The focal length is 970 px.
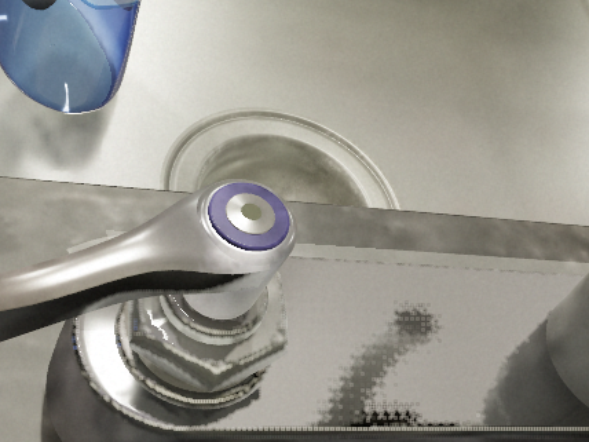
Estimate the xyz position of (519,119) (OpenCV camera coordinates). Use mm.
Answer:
(128, -58, 552)

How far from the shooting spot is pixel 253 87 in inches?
19.85

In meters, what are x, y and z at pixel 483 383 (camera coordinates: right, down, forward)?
(0.042, 0.036, 0.214)

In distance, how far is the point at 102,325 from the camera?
194 mm

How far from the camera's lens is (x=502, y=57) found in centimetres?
58.2

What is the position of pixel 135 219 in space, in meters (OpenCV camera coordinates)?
(-0.039, 0.000, 0.243)

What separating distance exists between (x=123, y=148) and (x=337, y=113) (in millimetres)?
120

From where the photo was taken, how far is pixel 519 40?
0.60 meters

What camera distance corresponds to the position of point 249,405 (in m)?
0.19

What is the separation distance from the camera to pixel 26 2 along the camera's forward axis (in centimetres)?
41.4

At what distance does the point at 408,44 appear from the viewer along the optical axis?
22.16 inches

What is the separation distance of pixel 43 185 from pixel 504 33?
418 mm

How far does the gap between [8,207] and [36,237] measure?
0.035ft

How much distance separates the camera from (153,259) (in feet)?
0.52

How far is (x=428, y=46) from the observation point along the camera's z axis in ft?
1.86
